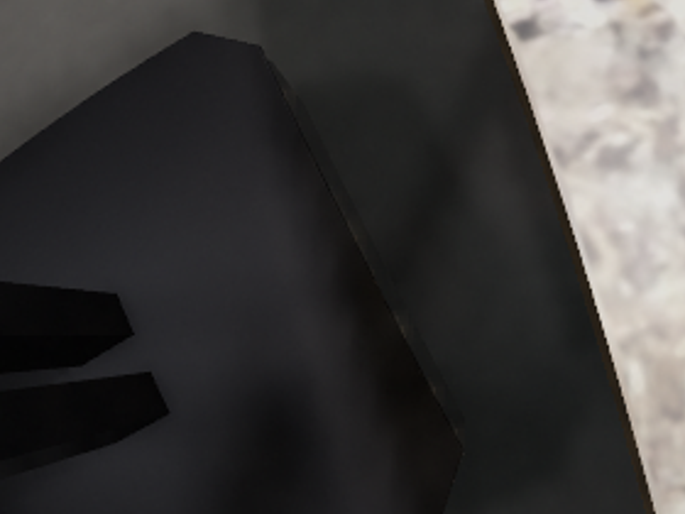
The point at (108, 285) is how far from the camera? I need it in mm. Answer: Somewhere near 733 millimetres.
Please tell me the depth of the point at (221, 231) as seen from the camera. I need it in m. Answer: Estimated at 0.713 metres.
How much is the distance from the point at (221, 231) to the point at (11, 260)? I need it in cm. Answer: Approximately 28.3 centimetres.
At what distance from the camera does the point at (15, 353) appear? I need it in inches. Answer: Somewhere near 21.9 inches.
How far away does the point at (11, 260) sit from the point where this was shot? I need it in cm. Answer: Approximately 76.3 centimetres.
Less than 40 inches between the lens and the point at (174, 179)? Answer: yes
